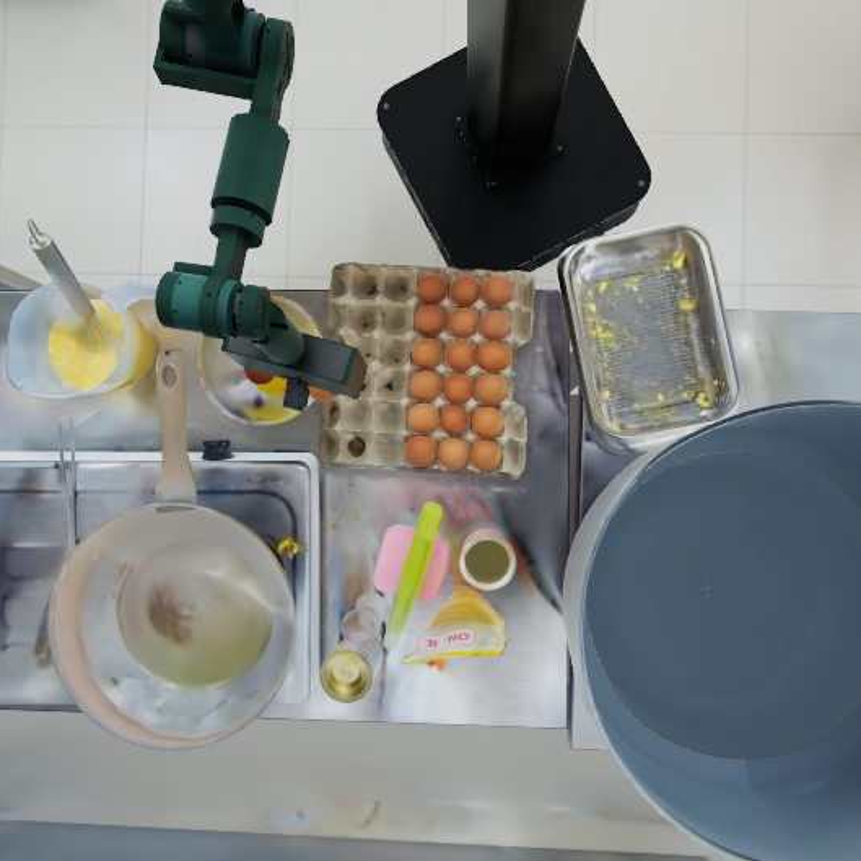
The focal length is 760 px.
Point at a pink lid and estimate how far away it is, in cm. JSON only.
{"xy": [394, 555], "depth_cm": 108.1}
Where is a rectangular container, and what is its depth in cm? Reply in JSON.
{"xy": [650, 300], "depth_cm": 112.9}
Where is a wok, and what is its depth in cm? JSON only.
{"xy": [142, 607], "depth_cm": 101.7}
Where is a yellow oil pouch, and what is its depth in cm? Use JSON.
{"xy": [479, 622], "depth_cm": 97.9}
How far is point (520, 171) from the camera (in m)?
1.614
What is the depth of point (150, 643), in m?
1.016
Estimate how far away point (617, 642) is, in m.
1.122
